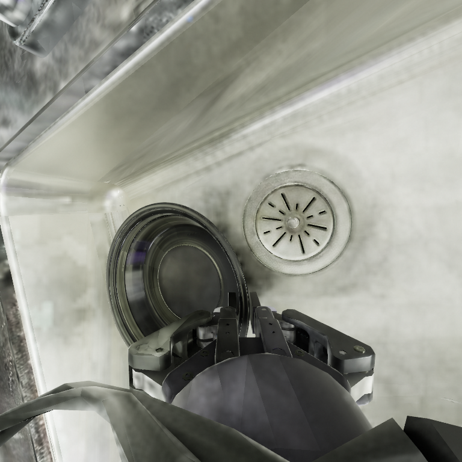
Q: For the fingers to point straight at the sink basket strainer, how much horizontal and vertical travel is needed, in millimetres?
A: 67 to the right, 89 up
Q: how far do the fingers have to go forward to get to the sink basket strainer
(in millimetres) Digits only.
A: 53
